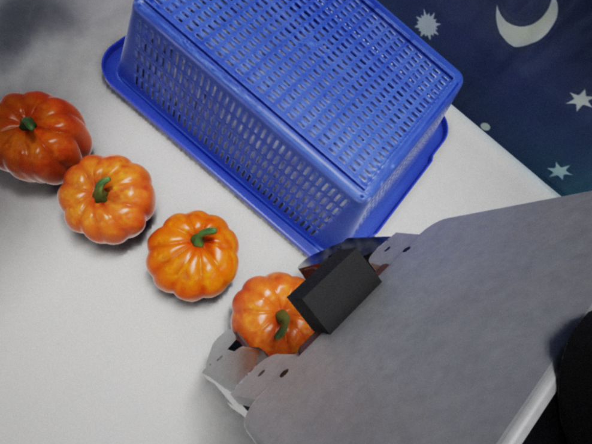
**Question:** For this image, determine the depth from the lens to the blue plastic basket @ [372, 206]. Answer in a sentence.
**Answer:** From the lens, the blue plastic basket @ [372, 206] is about 43 cm away.

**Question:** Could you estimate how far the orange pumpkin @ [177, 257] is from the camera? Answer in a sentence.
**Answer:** The camera sees the orange pumpkin @ [177, 257] at a depth of 36 cm.

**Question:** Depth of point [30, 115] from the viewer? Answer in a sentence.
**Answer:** The image puts point [30, 115] at a depth of 37 cm.

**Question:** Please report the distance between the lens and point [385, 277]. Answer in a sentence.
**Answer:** Looking through the camera, point [385, 277] is about 22 cm away.

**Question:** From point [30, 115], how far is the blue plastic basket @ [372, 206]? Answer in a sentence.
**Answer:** A straight line from point [30, 115] to the blue plastic basket @ [372, 206] would be 32 cm long.

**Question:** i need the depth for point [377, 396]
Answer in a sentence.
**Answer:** The range from the camera to point [377, 396] is 14 cm.

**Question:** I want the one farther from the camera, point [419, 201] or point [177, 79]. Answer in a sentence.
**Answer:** Checking point [419, 201] against point [177, 79], the farther from the camera turns out to be point [419, 201].

